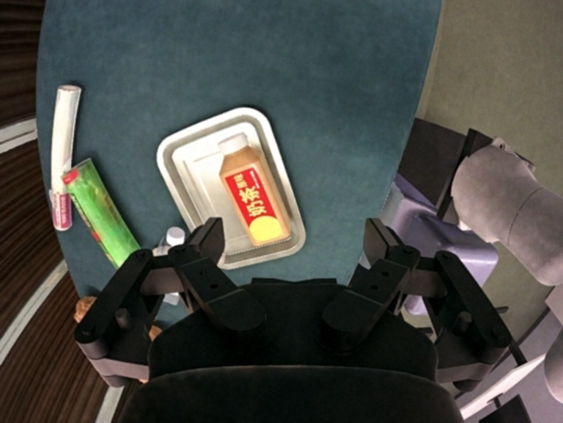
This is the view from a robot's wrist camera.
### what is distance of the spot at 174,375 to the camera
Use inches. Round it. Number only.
1

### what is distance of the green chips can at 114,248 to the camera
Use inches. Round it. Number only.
15

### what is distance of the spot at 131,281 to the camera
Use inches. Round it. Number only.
3

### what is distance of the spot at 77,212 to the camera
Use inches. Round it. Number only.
16

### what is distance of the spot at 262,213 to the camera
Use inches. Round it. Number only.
13

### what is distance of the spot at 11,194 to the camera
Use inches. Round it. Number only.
13

